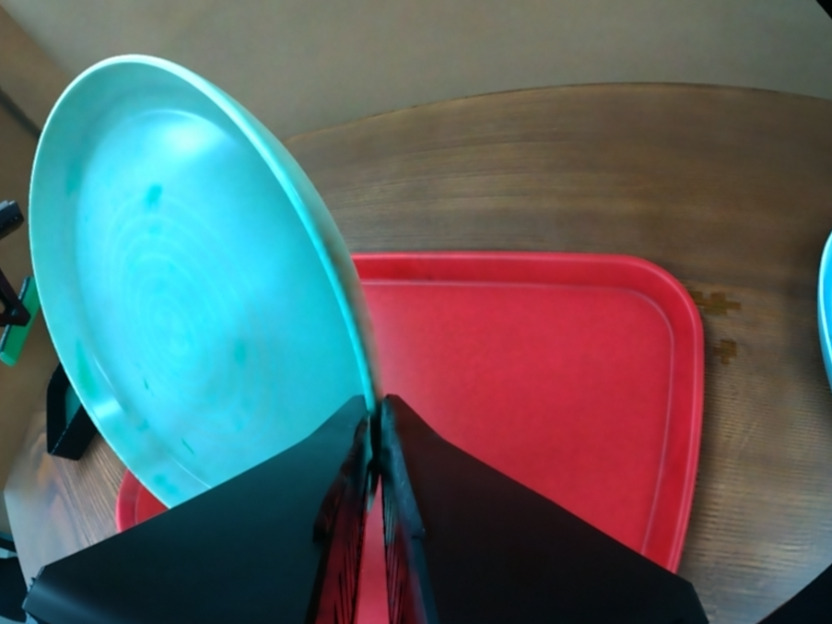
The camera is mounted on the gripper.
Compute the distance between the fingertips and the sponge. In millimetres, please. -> 412
